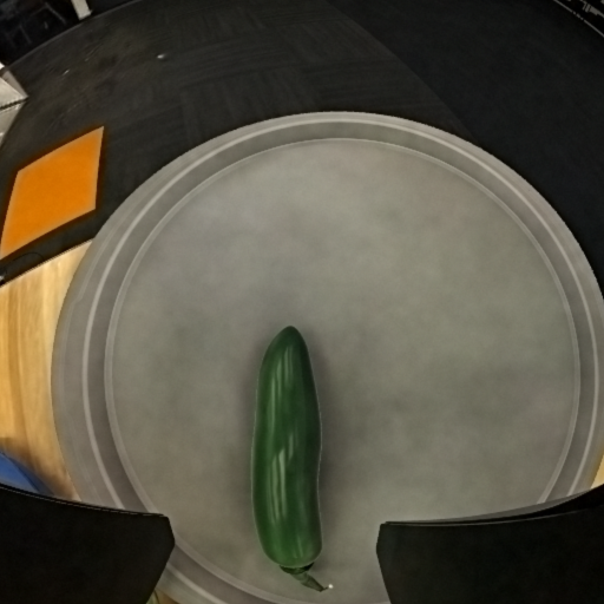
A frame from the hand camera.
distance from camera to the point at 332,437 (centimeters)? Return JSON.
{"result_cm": 14.5}
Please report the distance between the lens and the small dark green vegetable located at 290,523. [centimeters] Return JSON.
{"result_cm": 10.5}
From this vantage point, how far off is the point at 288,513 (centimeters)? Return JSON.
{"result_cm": 10.6}
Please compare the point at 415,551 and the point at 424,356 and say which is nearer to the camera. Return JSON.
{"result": "point at 415,551"}
